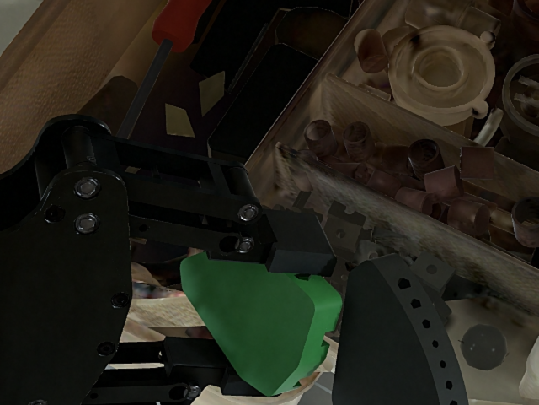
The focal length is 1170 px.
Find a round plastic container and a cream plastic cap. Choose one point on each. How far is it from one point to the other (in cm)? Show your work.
Round plastic container: at (534, 58), depth ≈ 46.8 cm
Cream plastic cap: at (457, 81), depth ≈ 47.2 cm
Gap in the image plane ≈ 3.1 cm
Depth gap = 47.2 − 46.8 = 0.4 cm
Total distance = √(gap in the image plane² + depth gap²) = √(3.1² + 0.4²) = 3.1 cm
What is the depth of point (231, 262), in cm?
31.9
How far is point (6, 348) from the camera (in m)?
0.29
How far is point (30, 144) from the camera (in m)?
0.55
